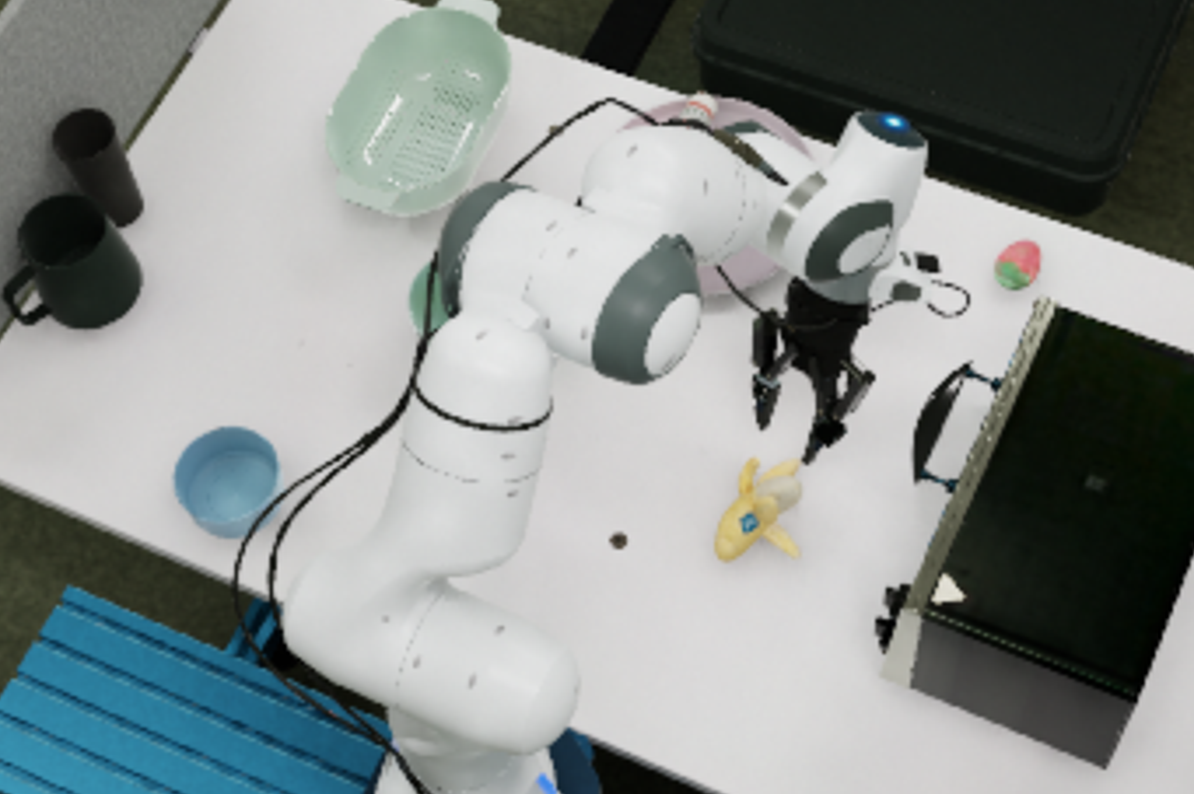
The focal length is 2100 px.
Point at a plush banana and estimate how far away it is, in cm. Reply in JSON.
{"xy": [761, 515], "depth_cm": 215.6}
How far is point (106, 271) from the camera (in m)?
2.33
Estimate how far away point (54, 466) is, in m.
2.32
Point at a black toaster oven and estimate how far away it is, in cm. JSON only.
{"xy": [992, 606], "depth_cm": 193.1}
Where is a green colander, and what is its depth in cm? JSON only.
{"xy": [418, 57], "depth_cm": 250.4}
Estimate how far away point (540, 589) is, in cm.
220.2
